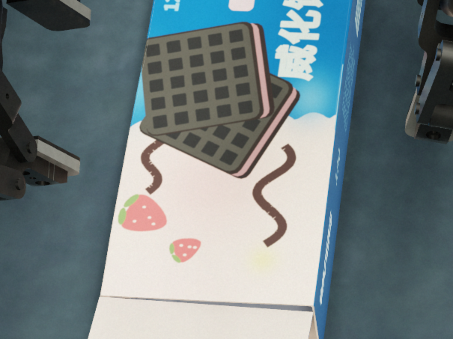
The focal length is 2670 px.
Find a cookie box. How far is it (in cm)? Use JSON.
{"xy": [210, 196], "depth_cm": 119.7}
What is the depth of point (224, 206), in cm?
119.3
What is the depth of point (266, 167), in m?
1.203
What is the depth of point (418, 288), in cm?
121.2
